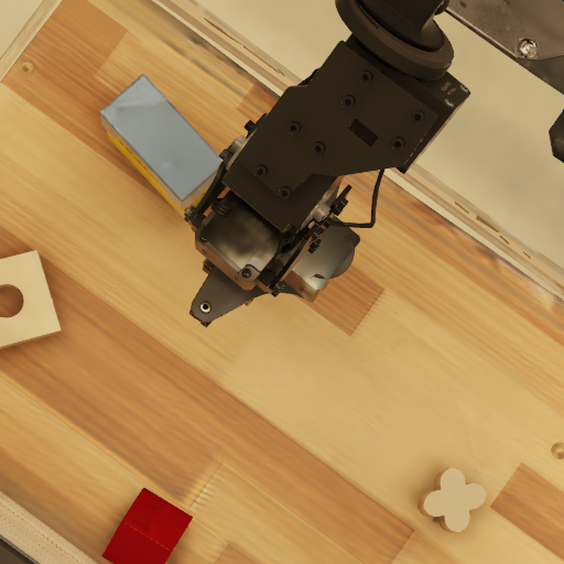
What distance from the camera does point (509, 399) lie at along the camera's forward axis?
1.040m

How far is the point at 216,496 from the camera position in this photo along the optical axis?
1026mm

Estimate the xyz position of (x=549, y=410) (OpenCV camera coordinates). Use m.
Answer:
(0.136, 0.066, 1.040)

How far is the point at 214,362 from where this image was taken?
1.035 meters

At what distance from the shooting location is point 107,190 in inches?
41.09

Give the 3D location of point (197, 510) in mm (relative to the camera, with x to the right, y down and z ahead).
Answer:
(-42, 115, 1025)

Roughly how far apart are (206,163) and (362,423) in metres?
0.158

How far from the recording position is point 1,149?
104.4 cm

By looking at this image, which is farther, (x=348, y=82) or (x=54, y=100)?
(x=54, y=100)

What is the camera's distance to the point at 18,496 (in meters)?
1.022

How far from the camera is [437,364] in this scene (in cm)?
104.0

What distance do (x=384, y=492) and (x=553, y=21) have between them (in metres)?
0.255

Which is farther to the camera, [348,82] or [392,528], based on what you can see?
[392,528]

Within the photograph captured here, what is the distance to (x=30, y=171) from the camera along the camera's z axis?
104.3 cm

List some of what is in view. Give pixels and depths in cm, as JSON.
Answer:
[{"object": "arch block", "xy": [185, 163], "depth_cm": 98.6}, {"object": "natural wood block", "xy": [29, 283], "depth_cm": 102.6}, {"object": "red block", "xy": [164, 521], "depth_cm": 101.4}, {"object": "wooden clover-shaped block", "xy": [453, 518], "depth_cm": 100.4}]

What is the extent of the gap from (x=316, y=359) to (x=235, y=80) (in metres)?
0.150

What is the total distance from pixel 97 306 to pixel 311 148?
12.20 inches
